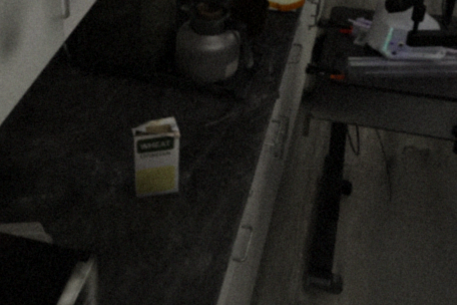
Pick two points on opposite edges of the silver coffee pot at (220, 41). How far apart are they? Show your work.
Actual size ≈ 18.7 cm
Edges: (176, 43), (250, 43)
Apparent size = 250 − 176 = 74 px
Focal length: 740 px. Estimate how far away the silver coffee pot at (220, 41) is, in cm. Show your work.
Depth = focal length × actual size ÷ apparent size = 740 × 18.7 ÷ 74 = 187.0 cm
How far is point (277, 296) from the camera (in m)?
2.393
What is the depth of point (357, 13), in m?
2.401
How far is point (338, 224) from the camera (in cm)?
264.9
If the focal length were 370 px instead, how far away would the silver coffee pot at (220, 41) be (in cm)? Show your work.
Depth = focal length × actual size ÷ apparent size = 370 × 18.7 ÷ 74 = 93.5 cm
